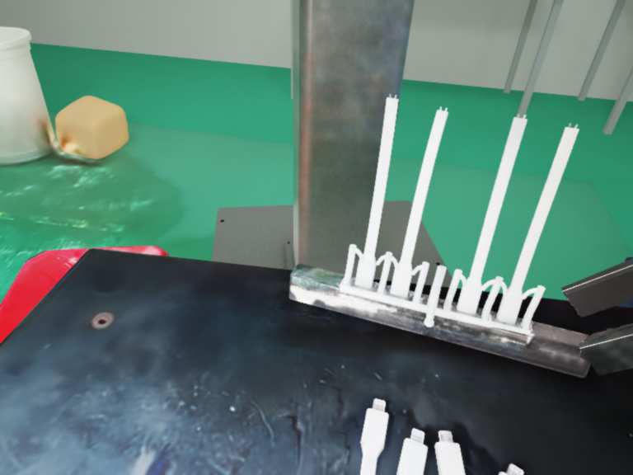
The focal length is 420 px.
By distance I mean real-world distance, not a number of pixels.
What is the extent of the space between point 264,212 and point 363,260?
0.83 meters

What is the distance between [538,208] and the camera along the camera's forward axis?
224 mm

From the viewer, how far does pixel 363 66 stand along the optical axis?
581 mm

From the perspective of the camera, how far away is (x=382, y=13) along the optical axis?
54.3 cm

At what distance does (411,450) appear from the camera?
195 mm

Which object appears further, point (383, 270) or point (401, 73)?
point (401, 73)

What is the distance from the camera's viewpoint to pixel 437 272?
24.7cm

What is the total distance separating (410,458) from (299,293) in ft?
0.38

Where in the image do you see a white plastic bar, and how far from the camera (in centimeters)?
(344, 289), 26.1 centimeters

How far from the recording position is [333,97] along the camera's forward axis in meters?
0.60

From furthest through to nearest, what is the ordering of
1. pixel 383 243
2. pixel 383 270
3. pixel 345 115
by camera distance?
pixel 383 243
pixel 345 115
pixel 383 270

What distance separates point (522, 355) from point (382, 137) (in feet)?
0.48

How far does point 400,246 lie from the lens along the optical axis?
98.1 centimetres

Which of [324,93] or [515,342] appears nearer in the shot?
[515,342]

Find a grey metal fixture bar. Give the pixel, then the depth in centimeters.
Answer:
[554, 351], 23.5 centimeters

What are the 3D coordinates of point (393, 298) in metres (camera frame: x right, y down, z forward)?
(0.047, 0.037, 0.255)

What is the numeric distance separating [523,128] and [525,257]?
2.77 inches

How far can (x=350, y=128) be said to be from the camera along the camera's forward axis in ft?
2.08

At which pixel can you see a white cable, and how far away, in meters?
[494,208], 0.230 meters

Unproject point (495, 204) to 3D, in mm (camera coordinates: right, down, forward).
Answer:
(98, -18, 230)
